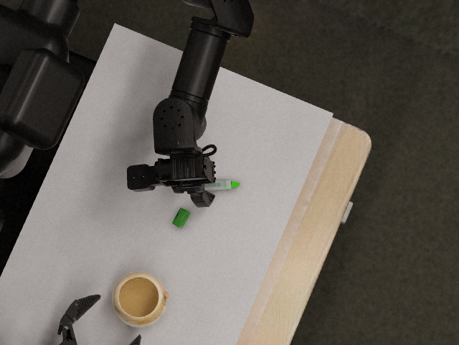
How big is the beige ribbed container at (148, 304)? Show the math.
True span ≈ 11.6 cm
Edge pixels: (119, 279), (159, 319)
Span in the image = √((159 - 119)² + (319 - 279)²) = 57 px
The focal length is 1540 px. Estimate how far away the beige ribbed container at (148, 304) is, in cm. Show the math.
Depth = focal length × true span / span in the image = 1540 × 11.6 / 57 = 313.4 cm
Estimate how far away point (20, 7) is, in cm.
266.9
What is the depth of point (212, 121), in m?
3.201
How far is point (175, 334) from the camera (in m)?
3.123
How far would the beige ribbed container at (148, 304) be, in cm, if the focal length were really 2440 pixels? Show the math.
Depth = focal length × true span / span in the image = 2440 × 11.6 / 57 = 496.6 cm
